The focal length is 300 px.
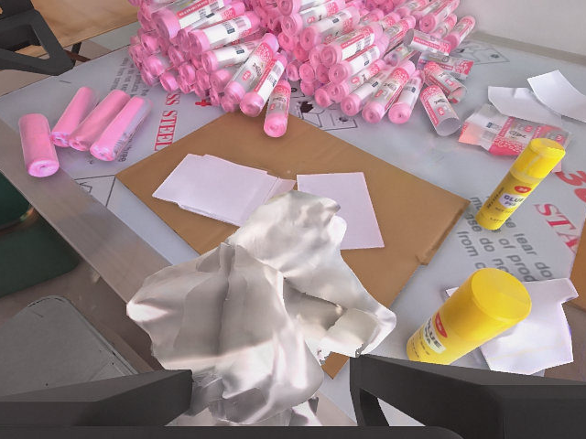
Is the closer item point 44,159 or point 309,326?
point 309,326

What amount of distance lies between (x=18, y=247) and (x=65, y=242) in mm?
103

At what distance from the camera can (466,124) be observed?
41.5 centimetres

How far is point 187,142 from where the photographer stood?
1.332 ft

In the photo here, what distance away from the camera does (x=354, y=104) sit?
16.82 inches

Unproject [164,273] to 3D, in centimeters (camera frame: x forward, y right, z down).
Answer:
(9.5, -4.1, 1.7)

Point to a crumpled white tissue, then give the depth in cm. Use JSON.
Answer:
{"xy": [275, 283], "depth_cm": 10.4}

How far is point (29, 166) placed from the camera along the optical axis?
352mm

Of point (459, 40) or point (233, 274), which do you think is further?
point (459, 40)

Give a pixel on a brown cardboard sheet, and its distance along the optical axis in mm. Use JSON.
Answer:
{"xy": [414, 230], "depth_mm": 315}

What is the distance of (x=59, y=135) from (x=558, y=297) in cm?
57.7

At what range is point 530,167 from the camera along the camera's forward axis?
0.259 m

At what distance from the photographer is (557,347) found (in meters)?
0.249

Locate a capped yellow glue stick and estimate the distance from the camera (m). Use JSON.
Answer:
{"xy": [433, 340], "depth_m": 0.202}

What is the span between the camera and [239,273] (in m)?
0.094

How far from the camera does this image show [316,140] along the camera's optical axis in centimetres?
40.8

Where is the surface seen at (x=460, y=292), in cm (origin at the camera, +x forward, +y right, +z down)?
(17.0, 9.1, 4.0)

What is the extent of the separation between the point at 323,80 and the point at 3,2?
34.5cm

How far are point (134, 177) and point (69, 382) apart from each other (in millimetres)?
316

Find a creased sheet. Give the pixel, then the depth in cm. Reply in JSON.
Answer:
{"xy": [513, 101], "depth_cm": 45.5}

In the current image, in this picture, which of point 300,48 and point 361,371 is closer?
point 361,371
